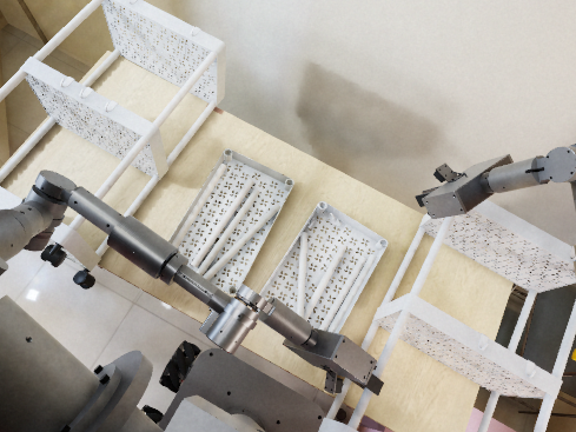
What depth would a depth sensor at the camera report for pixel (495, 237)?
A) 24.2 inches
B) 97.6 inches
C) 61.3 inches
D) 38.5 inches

D

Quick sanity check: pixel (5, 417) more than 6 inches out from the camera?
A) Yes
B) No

A

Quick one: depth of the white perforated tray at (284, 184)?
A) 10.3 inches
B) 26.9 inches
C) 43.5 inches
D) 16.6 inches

C

